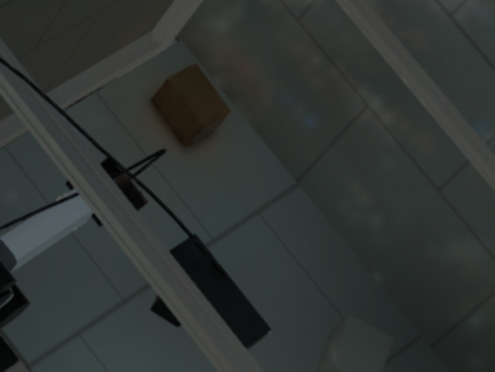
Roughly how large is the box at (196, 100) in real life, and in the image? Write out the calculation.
True span ≈ 11.5 cm
Opposite edges: (166, 123), (214, 88)
Span in the image = sqrt((214 - 166)^2 + (123 - 88)^2) = 59 px
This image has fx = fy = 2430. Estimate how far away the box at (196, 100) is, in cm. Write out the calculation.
Depth = focal length * true span / span in the image = 2430 * 11.5 / 59 = 473.6 cm
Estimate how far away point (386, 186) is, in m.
4.50
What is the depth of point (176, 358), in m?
4.37
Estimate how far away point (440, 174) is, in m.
4.38
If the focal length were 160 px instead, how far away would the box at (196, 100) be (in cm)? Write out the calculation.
Depth = focal length * true span / span in the image = 160 * 11.5 / 59 = 31.2 cm
